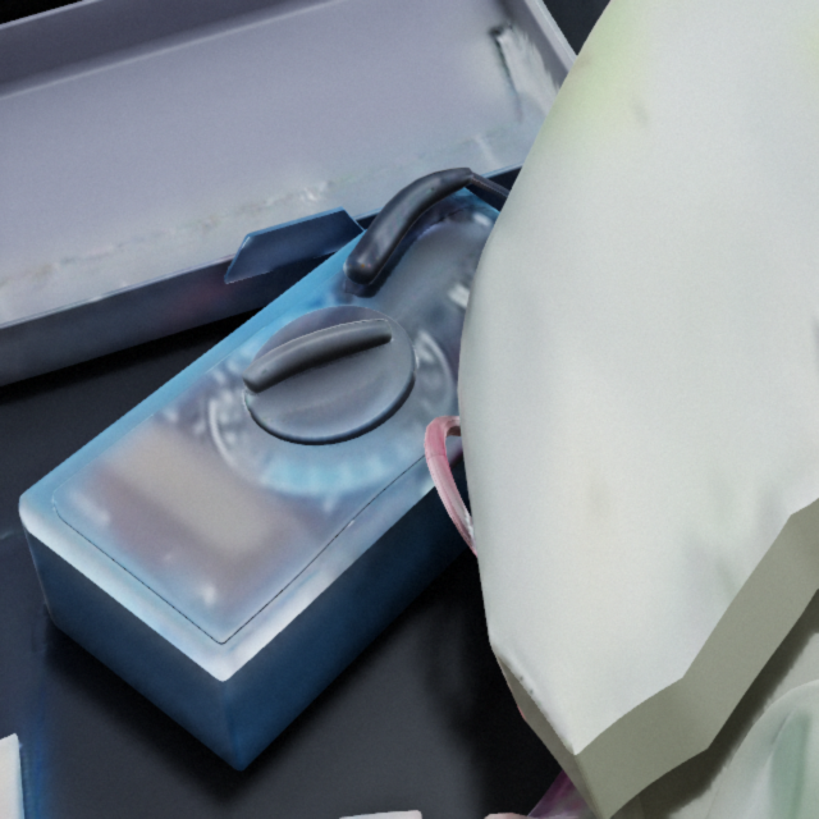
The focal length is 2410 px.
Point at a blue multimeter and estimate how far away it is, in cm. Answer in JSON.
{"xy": [274, 440], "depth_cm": 47.3}
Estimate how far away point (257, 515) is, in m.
0.46
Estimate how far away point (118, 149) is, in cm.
56.5
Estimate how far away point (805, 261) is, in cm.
42.0
